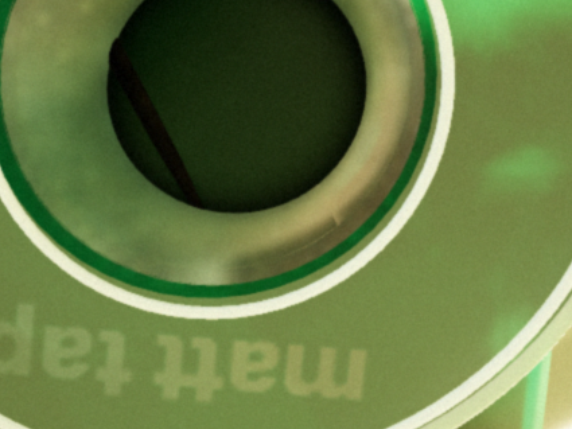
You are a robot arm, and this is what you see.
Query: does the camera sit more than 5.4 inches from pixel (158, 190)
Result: no
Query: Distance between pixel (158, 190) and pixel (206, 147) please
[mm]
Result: Roughly 6 millimetres.
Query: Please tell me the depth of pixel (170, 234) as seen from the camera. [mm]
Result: Somewhere near 87 millimetres.
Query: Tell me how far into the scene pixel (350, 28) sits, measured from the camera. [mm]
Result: Depth: 97 millimetres.
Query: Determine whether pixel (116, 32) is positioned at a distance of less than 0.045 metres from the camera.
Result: no
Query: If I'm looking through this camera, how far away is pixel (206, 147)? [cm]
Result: I'd say 9.7 centimetres.
